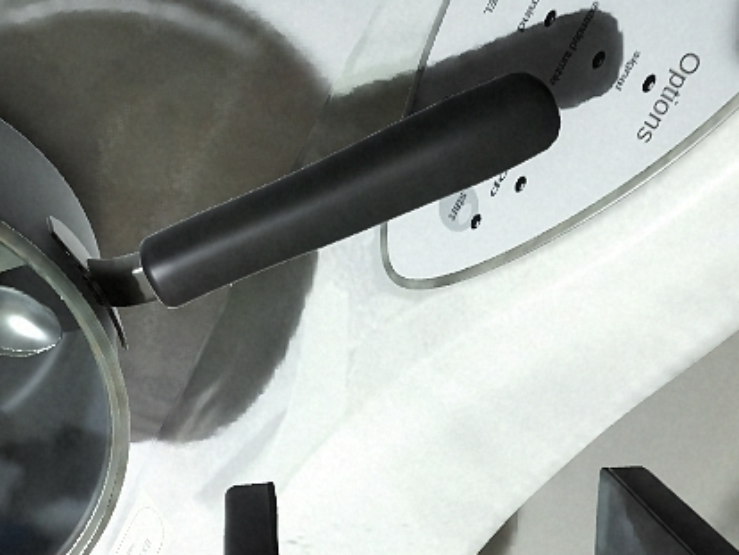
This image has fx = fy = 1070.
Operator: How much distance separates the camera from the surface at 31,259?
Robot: 12.1 inches.
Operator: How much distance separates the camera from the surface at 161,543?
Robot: 19.2 inches.
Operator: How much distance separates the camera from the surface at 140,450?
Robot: 19.6 inches.
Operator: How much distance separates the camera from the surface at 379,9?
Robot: 17.0 inches.
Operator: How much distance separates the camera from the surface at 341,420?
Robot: 16.7 inches.
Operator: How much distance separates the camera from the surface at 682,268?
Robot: 14.4 inches.
